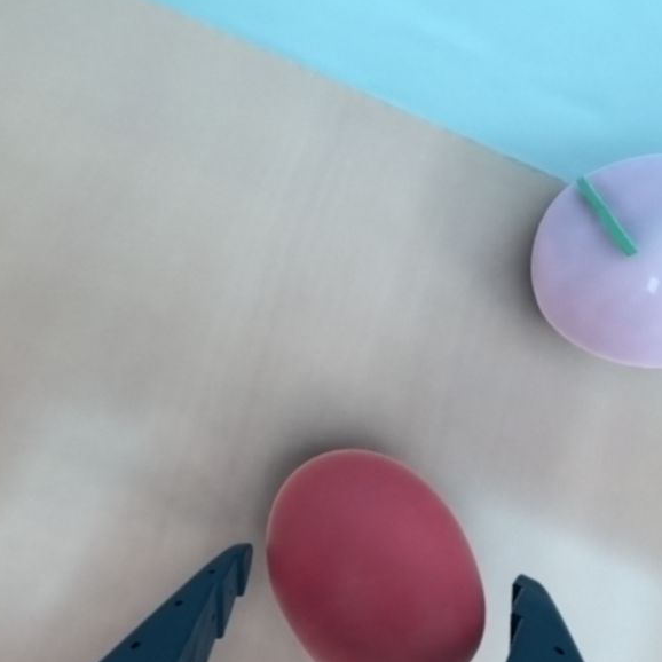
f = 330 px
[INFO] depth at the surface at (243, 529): 105 mm
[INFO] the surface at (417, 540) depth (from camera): 68 mm
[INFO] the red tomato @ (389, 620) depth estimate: 62 mm
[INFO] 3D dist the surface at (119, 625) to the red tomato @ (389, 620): 87 mm
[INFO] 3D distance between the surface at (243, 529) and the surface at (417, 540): 62 mm
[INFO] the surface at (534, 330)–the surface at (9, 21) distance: 210 mm
